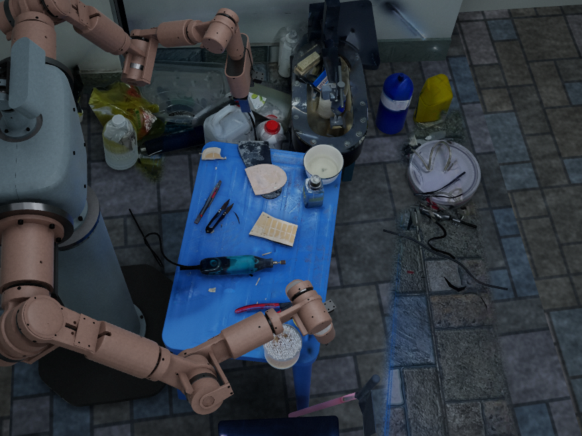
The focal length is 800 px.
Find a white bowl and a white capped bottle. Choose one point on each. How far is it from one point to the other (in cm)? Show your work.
White bowl: at (320, 160), depth ≈ 239.2 cm
White capped bottle: at (118, 140), depth ≈ 272.5 cm
Offset in the image plane ≈ 69.8 cm
Depth offset = 272.5 - 239.2 = 33.3 cm
Straight-line distance = √(offset in the image plane² + depth offset²) = √(69.8² + 33.3²) = 77.3 cm
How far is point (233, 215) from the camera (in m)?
2.280
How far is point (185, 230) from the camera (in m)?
2.242
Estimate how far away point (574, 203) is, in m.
2.989
